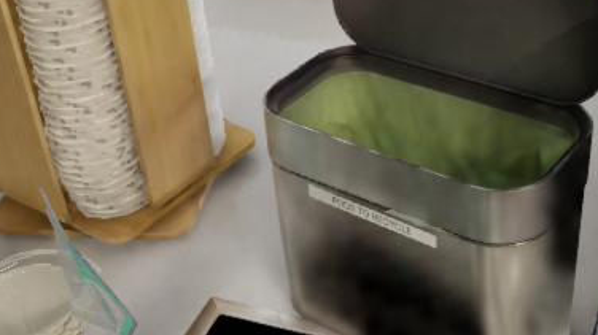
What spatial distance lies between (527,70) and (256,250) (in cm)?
35.1

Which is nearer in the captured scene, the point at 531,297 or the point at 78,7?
the point at 531,297

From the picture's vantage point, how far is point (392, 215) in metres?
0.687

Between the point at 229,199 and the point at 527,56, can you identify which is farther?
the point at 229,199

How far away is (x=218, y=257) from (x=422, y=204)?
31.8 cm

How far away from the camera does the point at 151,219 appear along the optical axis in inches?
37.30

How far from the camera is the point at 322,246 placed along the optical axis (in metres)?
0.762

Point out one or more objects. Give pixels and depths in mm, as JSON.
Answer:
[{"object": "recycling bin", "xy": [412, 204], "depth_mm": 664}]

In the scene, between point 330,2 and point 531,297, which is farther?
point 330,2

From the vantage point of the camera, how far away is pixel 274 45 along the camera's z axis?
1284 millimetres

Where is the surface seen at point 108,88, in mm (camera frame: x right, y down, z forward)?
(-179, -75, 877)

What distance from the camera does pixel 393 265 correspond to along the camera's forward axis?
71.7 centimetres

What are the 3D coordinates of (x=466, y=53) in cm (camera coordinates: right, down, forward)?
(13.2, -9.0, 72.3)

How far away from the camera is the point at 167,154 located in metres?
0.944

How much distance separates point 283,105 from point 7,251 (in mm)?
377

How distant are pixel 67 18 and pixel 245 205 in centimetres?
27.9

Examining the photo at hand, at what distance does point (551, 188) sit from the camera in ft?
2.046

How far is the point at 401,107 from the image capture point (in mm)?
794
